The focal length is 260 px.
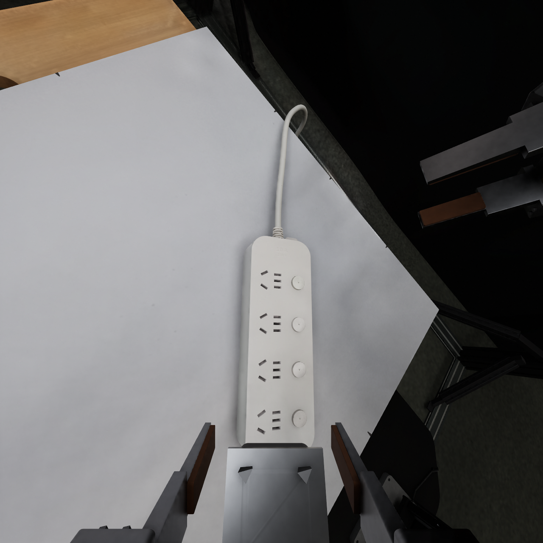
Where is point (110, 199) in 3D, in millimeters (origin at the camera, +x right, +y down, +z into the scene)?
(-152, -68, 244)

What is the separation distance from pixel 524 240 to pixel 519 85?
565mm

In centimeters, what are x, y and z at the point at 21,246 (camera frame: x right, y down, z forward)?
(-20.5, -2.1, 21.1)

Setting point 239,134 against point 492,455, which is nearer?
point 239,134

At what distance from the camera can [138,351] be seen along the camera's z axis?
0.226 metres

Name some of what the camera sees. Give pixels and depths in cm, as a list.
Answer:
- white power cord (281,157): 30.9 cm
- white power strip (277,352): 24.1 cm

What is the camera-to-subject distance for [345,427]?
0.934 ft

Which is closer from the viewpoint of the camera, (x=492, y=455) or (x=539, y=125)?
(x=539, y=125)

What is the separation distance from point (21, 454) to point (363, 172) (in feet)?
4.680

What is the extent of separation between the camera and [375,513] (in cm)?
10.2

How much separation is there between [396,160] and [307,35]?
0.659 meters

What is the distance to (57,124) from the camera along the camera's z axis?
9.46 inches

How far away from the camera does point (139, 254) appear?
243 mm

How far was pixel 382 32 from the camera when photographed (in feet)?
3.059

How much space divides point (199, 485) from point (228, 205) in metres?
0.242

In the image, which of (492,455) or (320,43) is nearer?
(320,43)

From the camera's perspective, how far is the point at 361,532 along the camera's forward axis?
0.586 meters

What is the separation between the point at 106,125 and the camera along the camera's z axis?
0.257 metres
